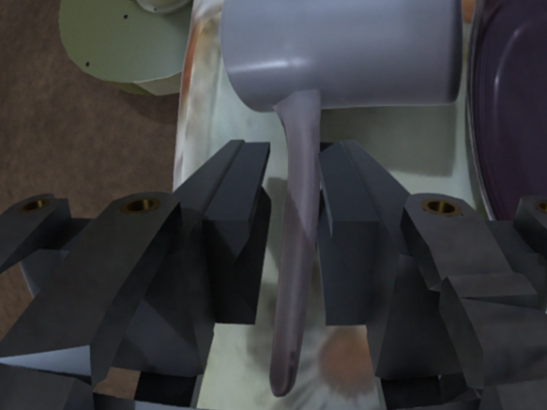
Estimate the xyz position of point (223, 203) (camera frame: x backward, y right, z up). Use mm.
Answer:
(-63, -9, 0)

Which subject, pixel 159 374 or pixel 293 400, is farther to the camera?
pixel 293 400

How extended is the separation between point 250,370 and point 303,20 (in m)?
0.129

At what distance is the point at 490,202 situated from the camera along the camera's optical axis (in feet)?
0.405

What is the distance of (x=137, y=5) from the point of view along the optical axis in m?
0.811

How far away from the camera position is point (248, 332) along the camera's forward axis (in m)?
0.138

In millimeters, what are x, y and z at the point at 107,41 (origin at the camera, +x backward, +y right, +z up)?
(-823, -442, 433)

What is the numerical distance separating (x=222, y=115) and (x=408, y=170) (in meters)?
0.073

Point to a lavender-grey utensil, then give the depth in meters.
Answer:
[277,21], 0.078 meters

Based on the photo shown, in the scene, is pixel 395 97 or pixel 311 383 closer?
pixel 395 97

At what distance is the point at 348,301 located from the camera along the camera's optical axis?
0.061m

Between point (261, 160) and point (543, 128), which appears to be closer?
point (261, 160)

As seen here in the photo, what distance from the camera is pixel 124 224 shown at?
0.042 m

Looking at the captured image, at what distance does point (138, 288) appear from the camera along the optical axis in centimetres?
3.4

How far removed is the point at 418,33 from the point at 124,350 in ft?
0.279

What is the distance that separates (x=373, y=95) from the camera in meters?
0.086

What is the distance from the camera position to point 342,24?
74 mm
